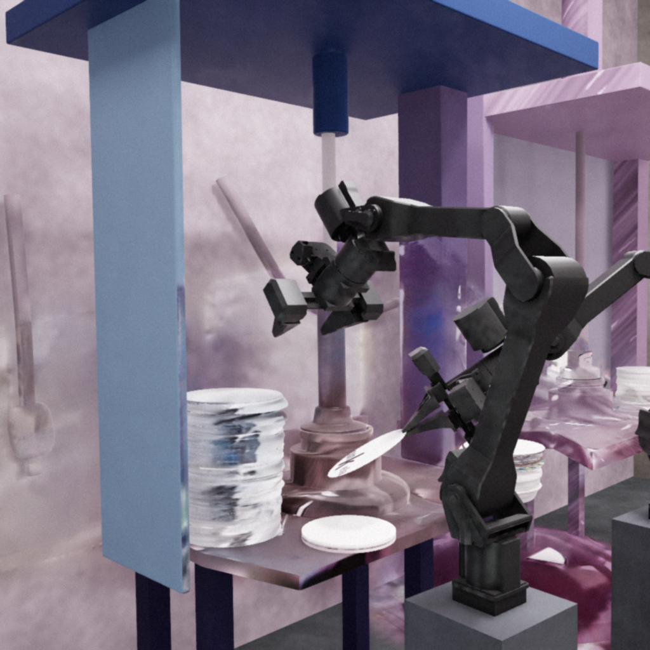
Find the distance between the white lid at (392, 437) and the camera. Approximately 1.161 meters.
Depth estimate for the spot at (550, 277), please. Approximately 0.768 meters.
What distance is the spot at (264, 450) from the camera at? Approximately 1.081 meters.
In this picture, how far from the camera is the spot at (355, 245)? Approximately 1.005 meters.
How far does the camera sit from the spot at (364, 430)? Approximately 1.299 meters.
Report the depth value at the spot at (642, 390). Approximately 2.170 meters.
